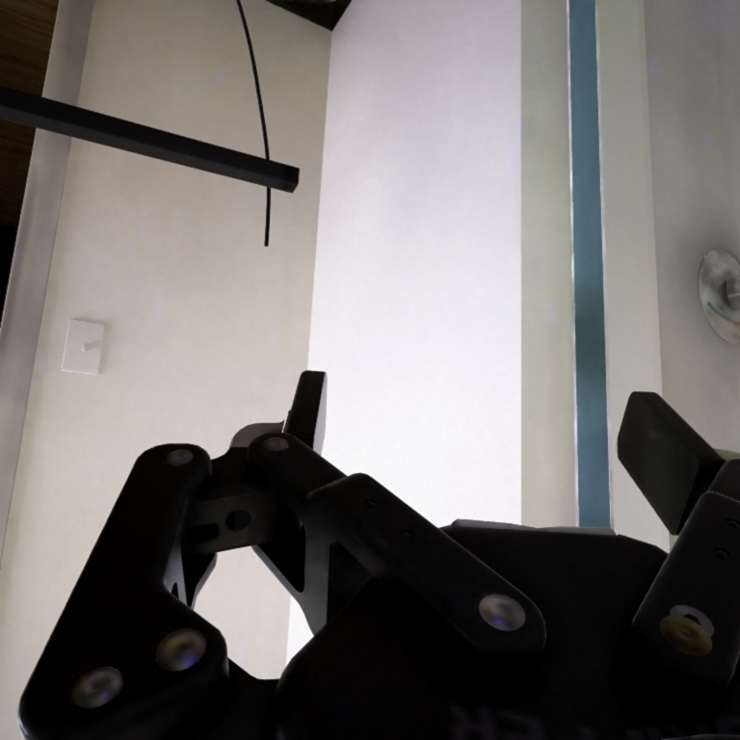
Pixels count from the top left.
1. With respect to the gripper, is point 582,39 located on the left or on the right? Tell me briefly.
I'm going with right.
2. I need to know whether point 587,241 is less than 0.03 m from the hand's fingertips.
no
3. By how much should the gripper move forward to bring its tips level with point 582,39, in meters? A rough figure will do. Tell me briefly.
0.05 m or so.
4. Teleop check: in the wrist view, should I jog up or down to line up with point 582,39, and how far, in meters? A rough figure will do. Tell me briefly.
It's 0.10 m up.
